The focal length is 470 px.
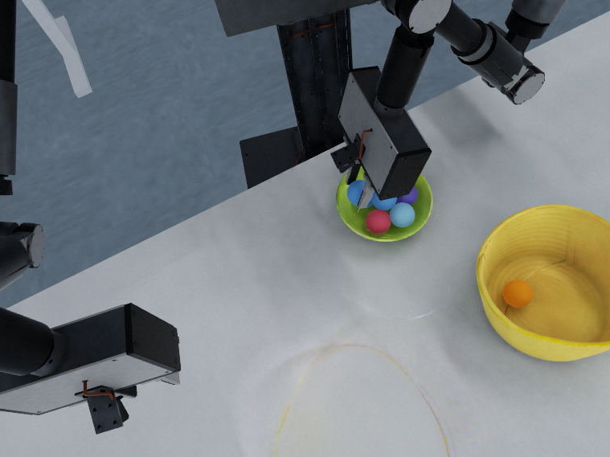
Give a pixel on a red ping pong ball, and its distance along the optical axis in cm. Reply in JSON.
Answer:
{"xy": [380, 225], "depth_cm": 72.5}

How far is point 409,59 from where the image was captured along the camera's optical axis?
1.585 ft

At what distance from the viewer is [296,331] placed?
707 mm

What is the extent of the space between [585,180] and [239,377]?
0.635 meters

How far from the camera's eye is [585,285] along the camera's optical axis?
0.675 metres

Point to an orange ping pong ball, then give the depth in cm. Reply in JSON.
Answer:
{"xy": [515, 294], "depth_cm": 64.6}

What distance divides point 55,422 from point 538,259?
76.3 cm

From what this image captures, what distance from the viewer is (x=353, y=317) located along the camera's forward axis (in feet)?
2.316

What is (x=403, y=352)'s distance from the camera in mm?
672

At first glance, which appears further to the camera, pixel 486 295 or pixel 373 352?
pixel 373 352

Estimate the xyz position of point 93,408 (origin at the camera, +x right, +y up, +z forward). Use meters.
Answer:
(-0.197, -0.168, 0.433)

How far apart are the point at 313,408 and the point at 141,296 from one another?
13.24 inches

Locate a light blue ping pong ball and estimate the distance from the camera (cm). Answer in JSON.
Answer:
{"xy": [405, 210], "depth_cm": 72.3}

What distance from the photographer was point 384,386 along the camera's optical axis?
654 mm

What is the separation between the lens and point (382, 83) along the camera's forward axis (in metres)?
0.524

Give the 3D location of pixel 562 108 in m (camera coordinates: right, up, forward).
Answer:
(0.462, 0.215, 0.835)

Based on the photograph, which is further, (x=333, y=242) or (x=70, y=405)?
(x=333, y=242)

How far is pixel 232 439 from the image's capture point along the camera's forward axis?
2.123 ft

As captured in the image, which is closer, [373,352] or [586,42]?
[373,352]

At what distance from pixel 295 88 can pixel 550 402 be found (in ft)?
2.597
